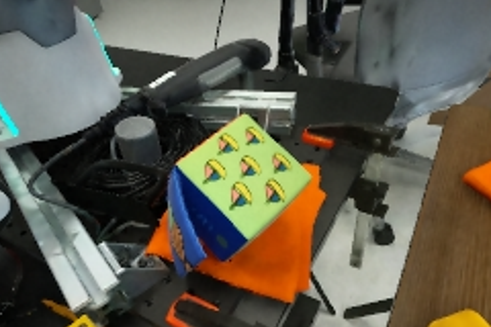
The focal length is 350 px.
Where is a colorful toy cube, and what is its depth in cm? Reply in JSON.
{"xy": [256, 193], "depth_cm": 24.6}
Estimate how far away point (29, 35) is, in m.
0.321
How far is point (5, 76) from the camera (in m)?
0.338
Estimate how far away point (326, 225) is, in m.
0.343
